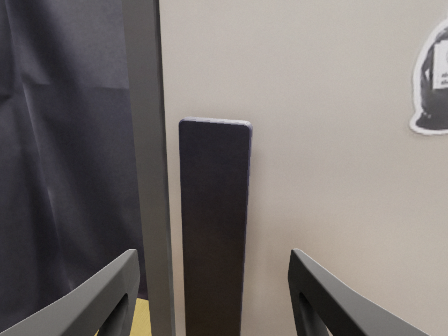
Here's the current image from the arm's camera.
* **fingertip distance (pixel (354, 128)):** 3.5 inches
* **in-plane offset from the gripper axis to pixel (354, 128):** 2.6 inches right, then 1.4 inches up
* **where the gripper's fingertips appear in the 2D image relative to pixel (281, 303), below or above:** above
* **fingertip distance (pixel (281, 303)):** 3.9 inches
